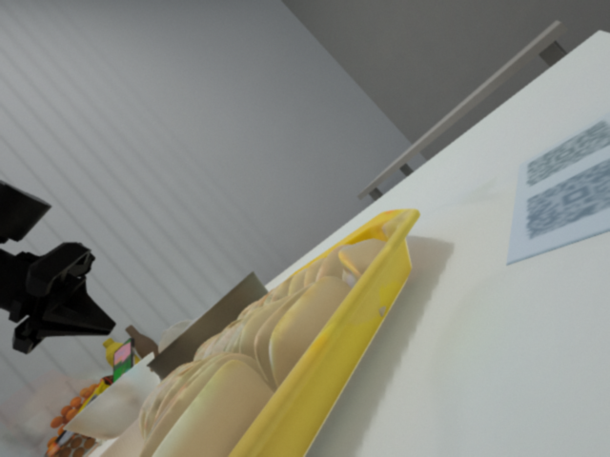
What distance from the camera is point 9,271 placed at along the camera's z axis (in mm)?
327

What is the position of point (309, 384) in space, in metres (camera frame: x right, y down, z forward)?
(0.001, 0.048, 0.084)

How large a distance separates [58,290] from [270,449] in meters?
0.394

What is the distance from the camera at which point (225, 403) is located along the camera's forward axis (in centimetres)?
8.4

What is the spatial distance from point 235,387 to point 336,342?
0.036m

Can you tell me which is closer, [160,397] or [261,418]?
[261,418]

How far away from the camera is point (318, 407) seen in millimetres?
86

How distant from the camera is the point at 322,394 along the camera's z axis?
8.7cm

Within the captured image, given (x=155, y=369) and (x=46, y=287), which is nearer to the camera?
(x=46, y=287)

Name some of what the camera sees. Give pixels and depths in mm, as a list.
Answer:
- yellow tray (303, 418): 81 mm

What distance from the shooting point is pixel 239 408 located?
84 millimetres

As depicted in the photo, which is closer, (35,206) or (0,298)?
(0,298)

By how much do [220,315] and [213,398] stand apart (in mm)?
293

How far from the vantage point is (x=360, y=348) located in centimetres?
10.2

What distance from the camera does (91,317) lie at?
357 mm

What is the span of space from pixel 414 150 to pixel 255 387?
163.7cm

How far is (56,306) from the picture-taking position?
32.9 cm

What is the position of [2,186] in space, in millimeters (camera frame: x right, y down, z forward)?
(-365, -51, 329)
